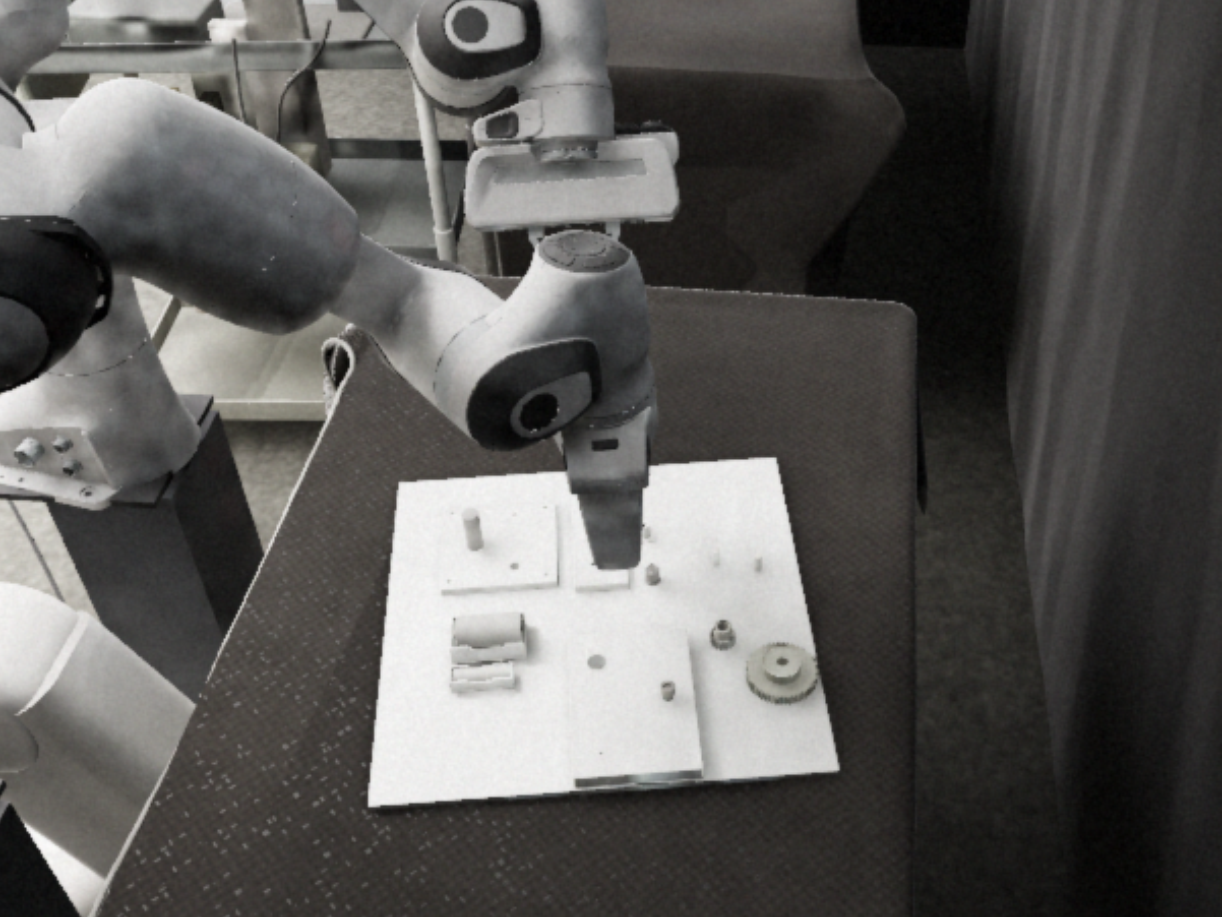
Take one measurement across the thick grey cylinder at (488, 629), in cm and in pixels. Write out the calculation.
Actual size ≈ 6.0 cm
Opposite edges: (453, 632), (522, 627)
Size in pixels = √((522 - 453)² + (632 - 627)²) = 69 px
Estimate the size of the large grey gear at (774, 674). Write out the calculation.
Actual size ≈ 6.1 cm
Opposite edges: (746, 674), (817, 674)
Size in pixels = 817 - 746 = 71 px
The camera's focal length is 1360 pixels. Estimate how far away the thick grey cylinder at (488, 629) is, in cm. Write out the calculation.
Depth = focal length · actual size / size in pixels = 1360 · 6.0 / 69 = 118.3 cm
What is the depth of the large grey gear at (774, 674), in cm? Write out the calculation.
Depth = focal length · actual size / size in pixels = 1360 · 6.1 / 71 = 116.8 cm
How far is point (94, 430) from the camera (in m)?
1.33
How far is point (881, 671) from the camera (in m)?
1.19
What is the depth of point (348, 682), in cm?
119.6
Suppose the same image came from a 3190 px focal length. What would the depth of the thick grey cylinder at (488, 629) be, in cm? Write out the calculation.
Depth = focal length · actual size / size in pixels = 3190 · 6.0 / 69 = 277.4 cm
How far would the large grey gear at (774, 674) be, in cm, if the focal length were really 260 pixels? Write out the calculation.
Depth = focal length · actual size / size in pixels = 260 · 6.1 / 71 = 22.3 cm
